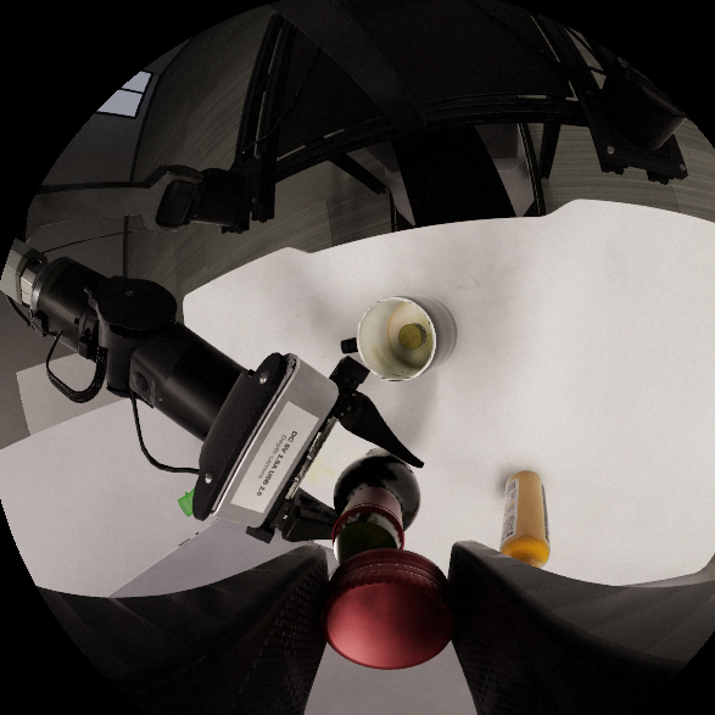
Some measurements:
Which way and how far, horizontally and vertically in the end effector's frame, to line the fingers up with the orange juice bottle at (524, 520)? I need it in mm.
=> Move the gripper 137 mm right and 61 mm down.
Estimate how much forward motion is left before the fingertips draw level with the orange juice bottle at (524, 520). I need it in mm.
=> Roughly 189 mm ahead of the tips.
